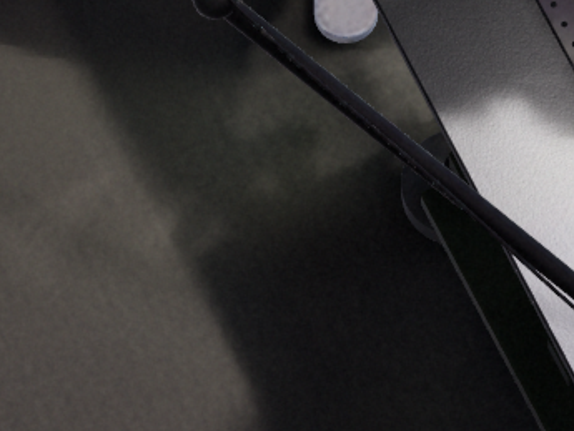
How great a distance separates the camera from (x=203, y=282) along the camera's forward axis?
18.151 feet

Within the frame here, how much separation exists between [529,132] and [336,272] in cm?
82.6

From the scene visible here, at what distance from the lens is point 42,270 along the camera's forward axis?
555.2 centimetres

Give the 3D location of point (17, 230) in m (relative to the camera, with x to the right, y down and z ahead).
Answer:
(-0.327, 0.018, 5.575)

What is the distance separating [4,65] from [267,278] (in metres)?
0.44

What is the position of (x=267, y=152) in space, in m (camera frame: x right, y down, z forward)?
(-0.024, -0.077, 5.596)

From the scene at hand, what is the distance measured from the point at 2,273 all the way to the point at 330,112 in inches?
17.58

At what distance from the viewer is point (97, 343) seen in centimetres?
550.9

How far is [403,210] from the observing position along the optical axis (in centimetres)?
555.4

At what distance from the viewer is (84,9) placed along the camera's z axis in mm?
5689

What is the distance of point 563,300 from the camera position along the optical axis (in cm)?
450.2

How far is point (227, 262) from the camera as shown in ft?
18.18

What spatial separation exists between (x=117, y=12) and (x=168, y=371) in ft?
1.59

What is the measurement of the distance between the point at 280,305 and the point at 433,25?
2.626ft

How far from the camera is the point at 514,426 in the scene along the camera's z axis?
543.4cm

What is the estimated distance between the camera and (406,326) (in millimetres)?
5493

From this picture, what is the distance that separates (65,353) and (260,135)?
14.37 inches

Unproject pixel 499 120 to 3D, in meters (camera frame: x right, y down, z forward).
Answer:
(0.220, -0.098, 4.745)

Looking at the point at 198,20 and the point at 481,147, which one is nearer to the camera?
the point at 481,147
